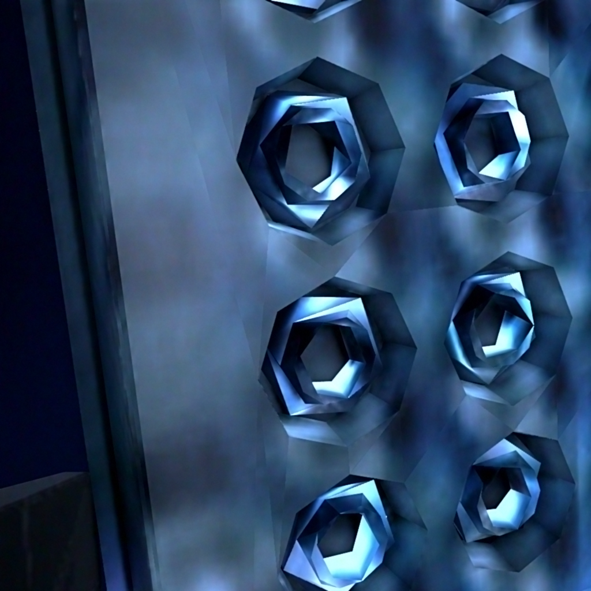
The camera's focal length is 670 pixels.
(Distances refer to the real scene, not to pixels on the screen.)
<question>For the log: distance between pixel (305,338) and pixel (434,492)?</question>
<answer>~22 mm.</answer>
<question>How far does the camera sit from pixel (253,72)?</question>
<answer>~57 mm.</answer>
<question>How far is pixel (305,338) from where the picture was taken?</question>
<answer>~63 mm.</answer>
<question>How far into the scene is pixel (434,492), counting from the camera?</question>
<answer>~70 mm.</answer>
<question>Quick one: depth of pixel (509,554)?</question>
<answer>~78 mm.</answer>
<question>How much distance lies between pixel (253,72) and pixel (159,548), point to point?</question>
<answer>~42 mm.</answer>
<question>What's the camera's distance to pixel (159,548)?</question>
<answer>~59 mm.</answer>
